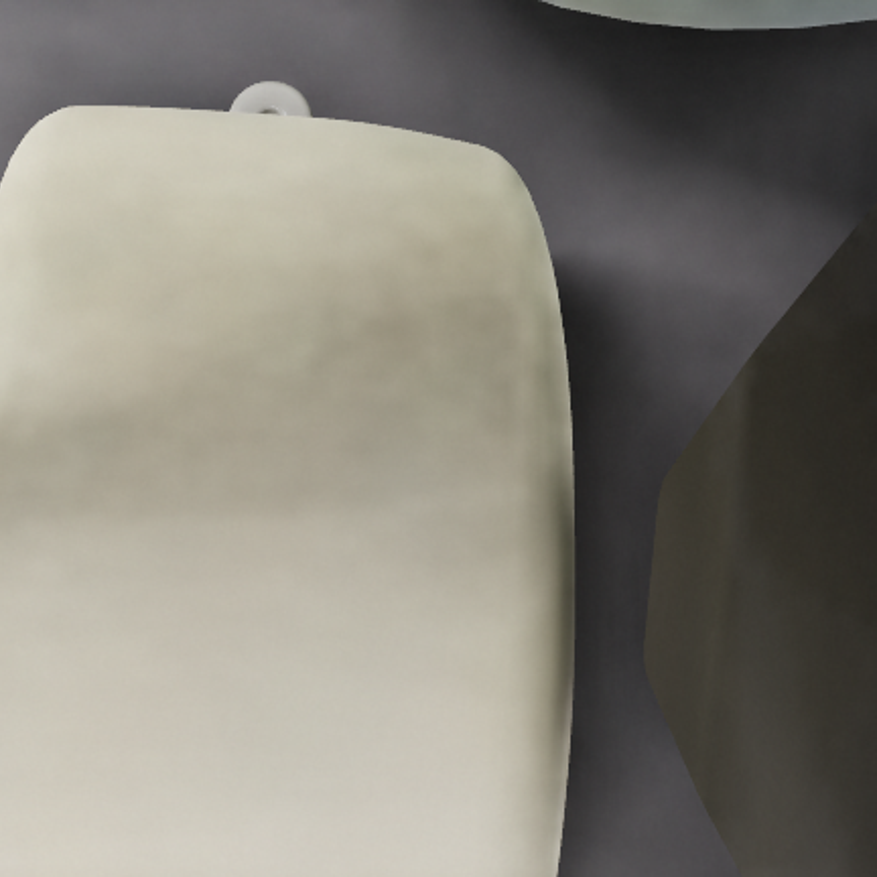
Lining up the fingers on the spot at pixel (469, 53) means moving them 27 mm right and 20 mm up.
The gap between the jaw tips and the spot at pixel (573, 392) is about 50 mm.
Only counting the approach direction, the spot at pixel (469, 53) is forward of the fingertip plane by 50 mm.
